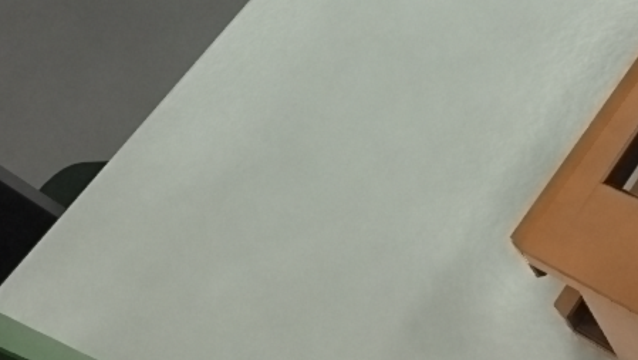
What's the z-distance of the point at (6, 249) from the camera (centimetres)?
67.6 centimetres or so.
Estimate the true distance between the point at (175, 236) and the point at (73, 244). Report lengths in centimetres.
Somewhere around 2.9 centimetres.
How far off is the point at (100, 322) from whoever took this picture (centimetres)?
Roughly 17.6 centimetres.
